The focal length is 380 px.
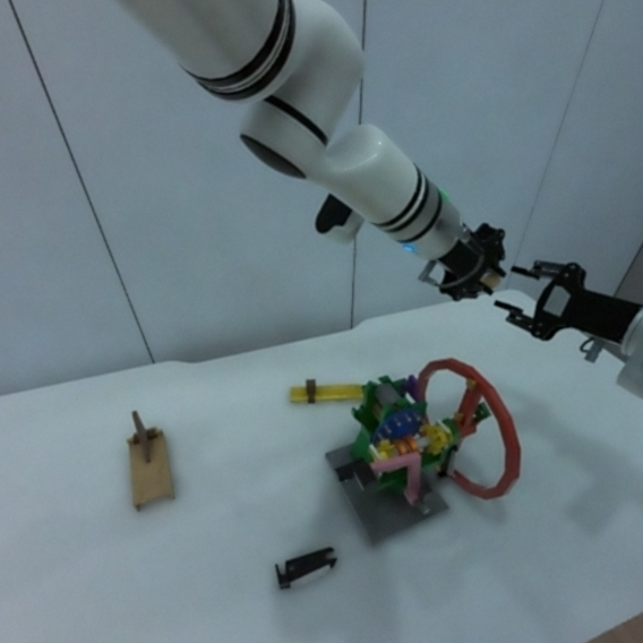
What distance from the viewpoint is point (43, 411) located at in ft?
2.04

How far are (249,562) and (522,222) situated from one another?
818mm

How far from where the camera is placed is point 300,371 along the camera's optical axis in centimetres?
69.5

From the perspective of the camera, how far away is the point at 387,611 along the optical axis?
0.38 metres

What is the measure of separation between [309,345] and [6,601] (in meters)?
0.55

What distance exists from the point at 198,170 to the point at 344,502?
508 mm

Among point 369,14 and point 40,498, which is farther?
point 369,14

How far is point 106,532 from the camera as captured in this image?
454 mm

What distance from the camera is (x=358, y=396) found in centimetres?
62.9

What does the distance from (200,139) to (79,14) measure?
16.4 cm

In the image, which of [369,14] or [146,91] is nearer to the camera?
[146,91]

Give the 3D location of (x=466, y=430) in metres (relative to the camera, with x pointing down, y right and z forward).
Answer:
(0.134, 0.176, 0.446)

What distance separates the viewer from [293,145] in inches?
9.96

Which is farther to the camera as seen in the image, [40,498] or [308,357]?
[308,357]

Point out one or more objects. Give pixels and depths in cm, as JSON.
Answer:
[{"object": "flywheel", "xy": [495, 404], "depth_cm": 38.6}, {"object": "sheaf", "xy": [356, 391], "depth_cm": 63.8}, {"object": "lever", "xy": [369, 479], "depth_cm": 36.5}, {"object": "black tapered plate", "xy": [309, 569], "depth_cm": 40.9}]

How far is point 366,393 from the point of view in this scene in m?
0.47

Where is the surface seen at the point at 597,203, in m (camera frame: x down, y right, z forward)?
(-0.253, 0.610, 0.871)

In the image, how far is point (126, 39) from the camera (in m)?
0.49
